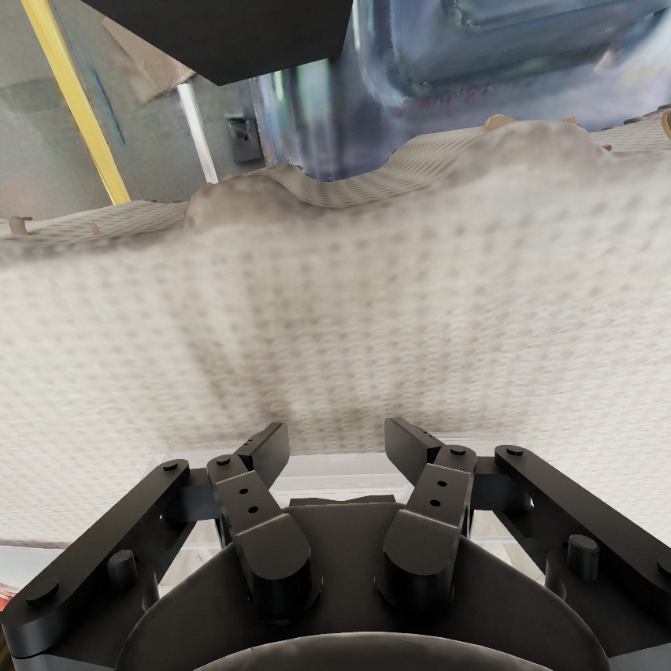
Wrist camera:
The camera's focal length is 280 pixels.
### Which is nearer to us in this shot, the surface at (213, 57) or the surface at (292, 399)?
surface at (292, 399)

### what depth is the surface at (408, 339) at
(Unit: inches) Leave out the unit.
5.2

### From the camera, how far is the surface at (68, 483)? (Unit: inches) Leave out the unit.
7.0

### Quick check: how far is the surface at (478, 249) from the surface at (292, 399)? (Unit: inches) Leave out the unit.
4.2

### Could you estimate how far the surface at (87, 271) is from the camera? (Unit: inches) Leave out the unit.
4.3

